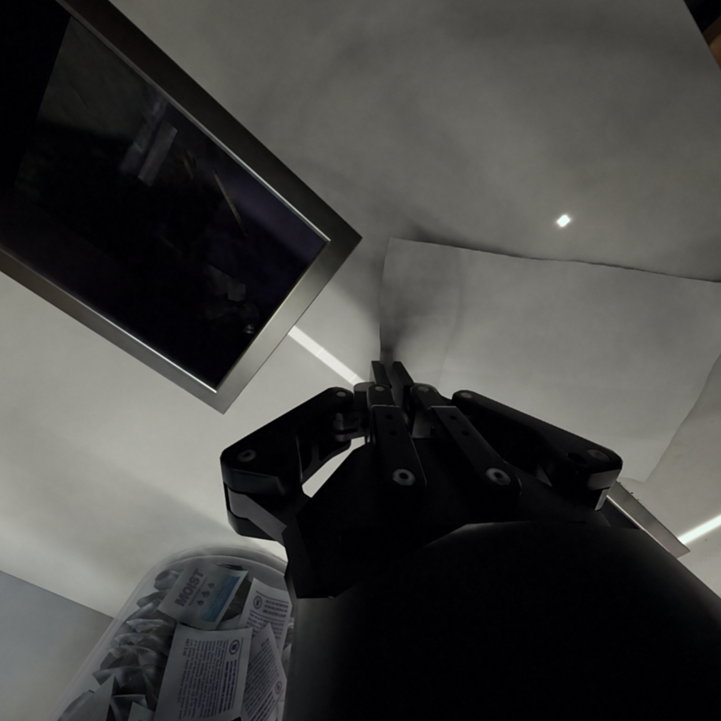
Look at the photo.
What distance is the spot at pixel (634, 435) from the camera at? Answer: approx. 23.6 cm
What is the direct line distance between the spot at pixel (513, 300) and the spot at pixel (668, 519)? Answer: approx. 30.0 cm
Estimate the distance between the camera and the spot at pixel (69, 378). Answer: approx. 22.0 cm
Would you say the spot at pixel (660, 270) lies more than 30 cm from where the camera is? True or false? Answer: false
